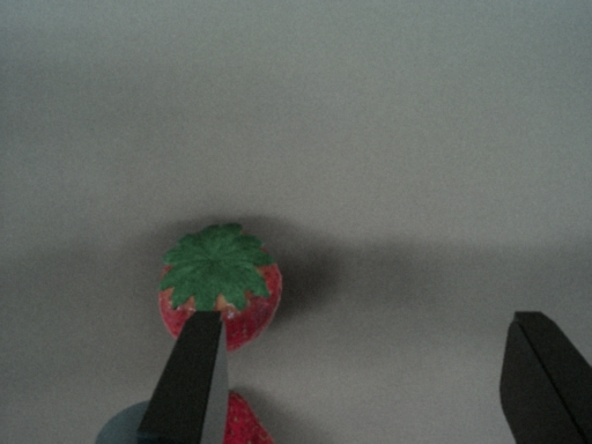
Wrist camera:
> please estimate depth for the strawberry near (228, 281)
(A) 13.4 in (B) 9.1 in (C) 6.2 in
C
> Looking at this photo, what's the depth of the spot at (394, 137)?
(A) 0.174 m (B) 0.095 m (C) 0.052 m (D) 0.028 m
A
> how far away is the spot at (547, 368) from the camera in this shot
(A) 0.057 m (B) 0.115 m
B
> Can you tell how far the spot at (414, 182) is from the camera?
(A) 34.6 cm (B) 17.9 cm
B
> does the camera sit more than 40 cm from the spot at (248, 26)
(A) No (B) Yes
A
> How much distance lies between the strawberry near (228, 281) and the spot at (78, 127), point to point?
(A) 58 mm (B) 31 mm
A
